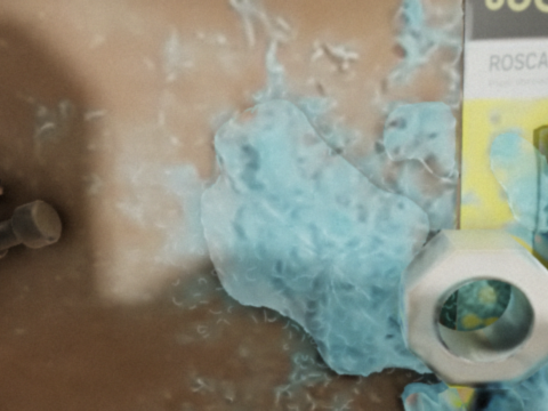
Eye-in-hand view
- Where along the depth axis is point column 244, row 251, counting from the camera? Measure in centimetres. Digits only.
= 17.0
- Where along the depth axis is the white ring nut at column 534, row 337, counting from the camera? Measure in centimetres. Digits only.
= 14.4
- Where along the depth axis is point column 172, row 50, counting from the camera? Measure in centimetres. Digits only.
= 16.3
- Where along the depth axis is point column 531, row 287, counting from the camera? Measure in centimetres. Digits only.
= 14.0
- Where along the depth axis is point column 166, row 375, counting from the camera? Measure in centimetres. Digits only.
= 19.8
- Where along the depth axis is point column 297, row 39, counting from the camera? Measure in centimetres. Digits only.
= 15.6
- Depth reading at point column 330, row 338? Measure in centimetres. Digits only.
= 17.5
